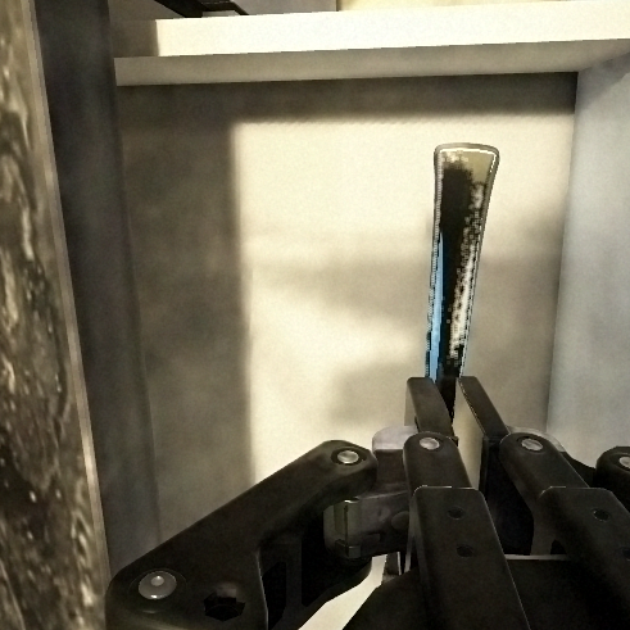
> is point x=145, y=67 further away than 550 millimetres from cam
no
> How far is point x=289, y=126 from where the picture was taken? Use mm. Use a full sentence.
The estimated depth of point x=289, y=126 from the camera is 304 millimetres.
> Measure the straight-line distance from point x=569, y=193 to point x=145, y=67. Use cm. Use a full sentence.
Measured in 3D, the distance from point x=569, y=193 to point x=145, y=67 is 21.1 centimetres.
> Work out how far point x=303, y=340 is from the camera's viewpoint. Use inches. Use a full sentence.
Relative to the camera, point x=303, y=340 sits at a depth of 13.3 inches.
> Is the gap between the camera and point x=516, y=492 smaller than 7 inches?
yes
